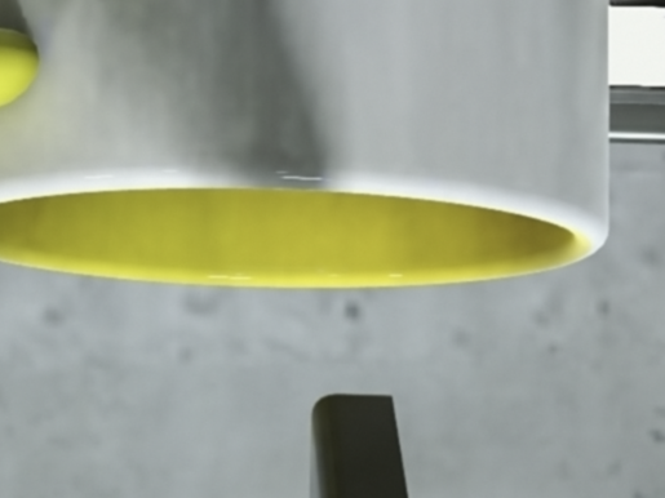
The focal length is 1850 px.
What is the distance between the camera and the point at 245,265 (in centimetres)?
26.2

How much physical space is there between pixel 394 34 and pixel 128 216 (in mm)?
78

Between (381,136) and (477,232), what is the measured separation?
0.065 metres

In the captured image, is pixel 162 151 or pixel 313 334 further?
pixel 313 334

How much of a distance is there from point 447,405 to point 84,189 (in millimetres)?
241

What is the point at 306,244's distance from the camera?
0.262m

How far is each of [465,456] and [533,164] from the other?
0.753 feet

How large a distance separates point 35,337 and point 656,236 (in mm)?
144

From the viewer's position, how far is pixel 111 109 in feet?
0.615

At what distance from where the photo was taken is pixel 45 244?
9.71 inches

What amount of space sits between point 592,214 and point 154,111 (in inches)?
2.07

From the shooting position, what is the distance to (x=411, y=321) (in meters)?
0.422

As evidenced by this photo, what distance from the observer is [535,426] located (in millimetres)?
421

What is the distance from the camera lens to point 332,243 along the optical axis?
261 millimetres

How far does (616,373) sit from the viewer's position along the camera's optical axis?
424 mm

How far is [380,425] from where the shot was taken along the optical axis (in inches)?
6.18

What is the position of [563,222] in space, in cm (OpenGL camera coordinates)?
(2.5, 0.3, -20.4)

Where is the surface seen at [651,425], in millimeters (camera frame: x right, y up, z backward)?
(73, -40, -423)

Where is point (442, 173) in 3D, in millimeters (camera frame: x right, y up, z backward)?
(11, 8, -189)
